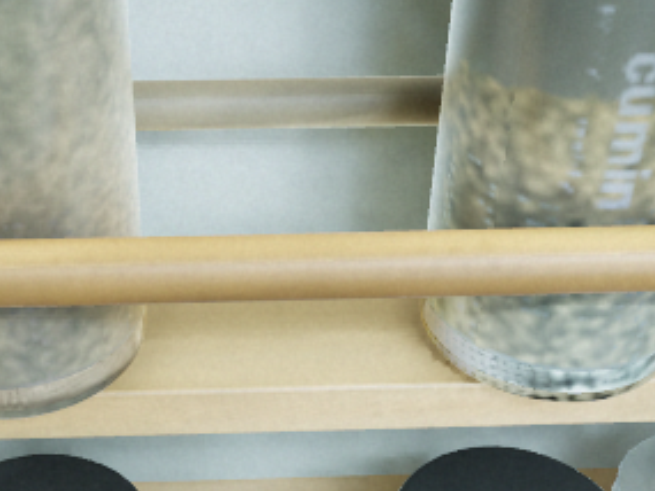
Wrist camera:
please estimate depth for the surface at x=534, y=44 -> 17.3 centimeters
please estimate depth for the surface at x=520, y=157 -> 18.3 centimeters
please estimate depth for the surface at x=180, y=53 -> 23.9 centimeters
